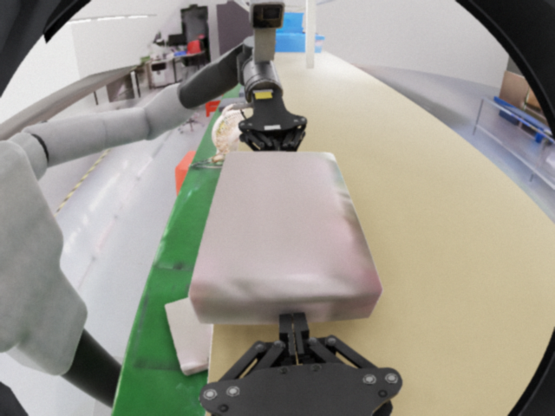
In the wrist camera image, pointing straight at the pale rectangular box at (270,244) requires the gripper to move up.
The point at (259,140) lies roughly nine inches from the fingertips.
The arm brings its fingertips to the point at (384,322) by translating the gripper three inches right, one inch down and one inch forward.
For the arm to point straight at the point at (427,171), its up/down shift in the gripper's own frame is two inches up.
The forward offset of the point at (427,171) from the gripper's fingertips along the gripper's axis is ten inches.
